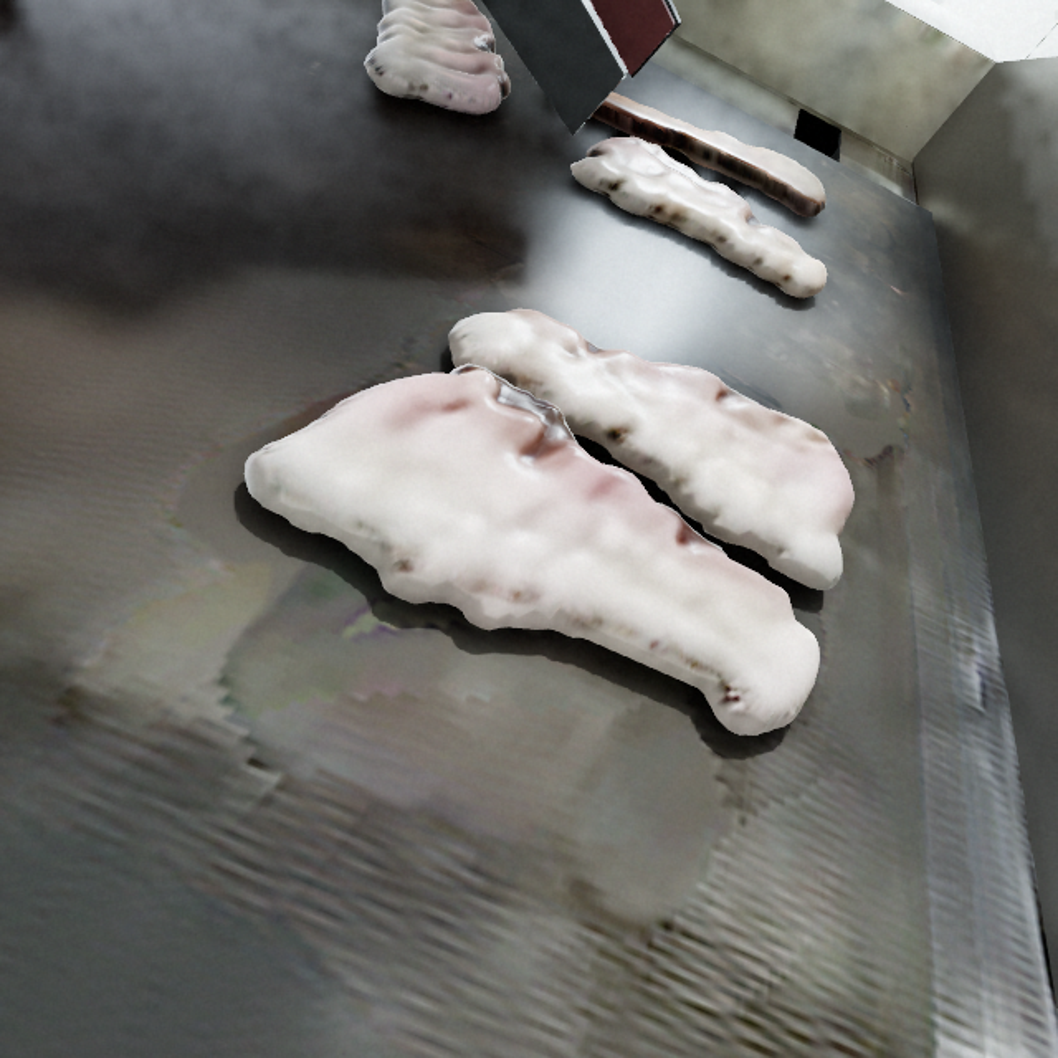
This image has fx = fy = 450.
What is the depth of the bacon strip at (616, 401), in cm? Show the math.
Physical size ≈ 12.3 cm
Edges: (463, 319), (844, 525)
Apparent size = sqrt((844 - 463)^2 + (525 - 319)^2) = 433 px
Depth = focal length * physical size / apparent size = 450 * 12.3 / 433 = 12.8 cm
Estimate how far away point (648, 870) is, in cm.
8.7
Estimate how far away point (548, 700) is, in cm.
9.6
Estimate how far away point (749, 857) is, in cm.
9.2
